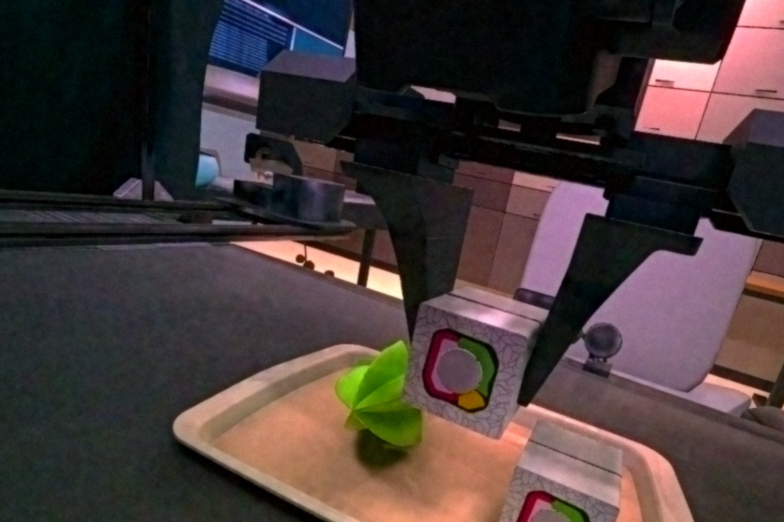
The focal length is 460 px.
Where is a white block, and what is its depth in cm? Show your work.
Pixel: (476, 386)
Edges: (449, 420), (483, 305)
Size in the image = sqrt((483 - 449)^2 + (420 - 305)^2) = 120 px
Real size ≈ 4.1 cm
Distance from the camera = focal length * real size / size in the image = 460 * 4.1 / 120 = 15.7 cm
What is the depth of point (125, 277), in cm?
39.2
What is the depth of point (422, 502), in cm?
19.4
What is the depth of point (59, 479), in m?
0.17
